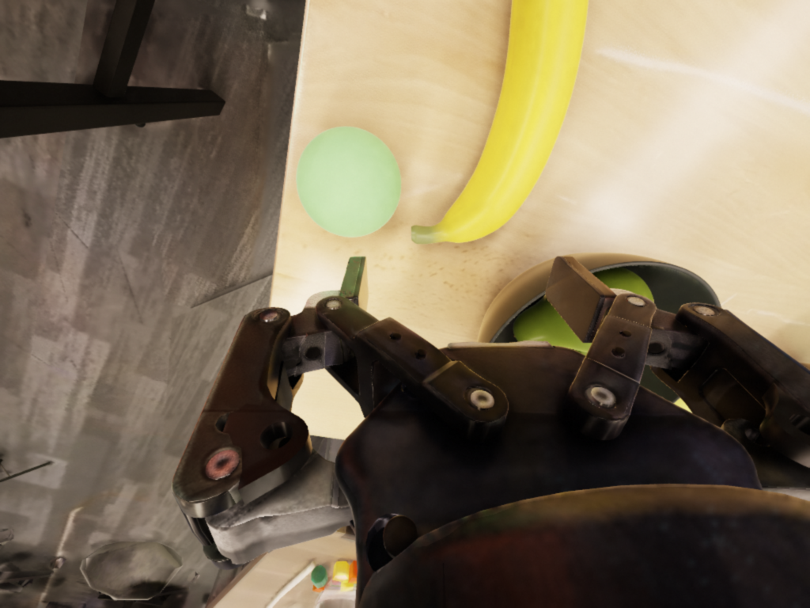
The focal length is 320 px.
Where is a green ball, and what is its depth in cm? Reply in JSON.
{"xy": [329, 191], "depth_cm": 16.3}
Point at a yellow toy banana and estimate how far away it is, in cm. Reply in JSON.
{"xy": [509, 172], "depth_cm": 18.2}
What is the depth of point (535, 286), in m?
0.203
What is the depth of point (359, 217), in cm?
17.3
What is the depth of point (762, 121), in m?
0.212
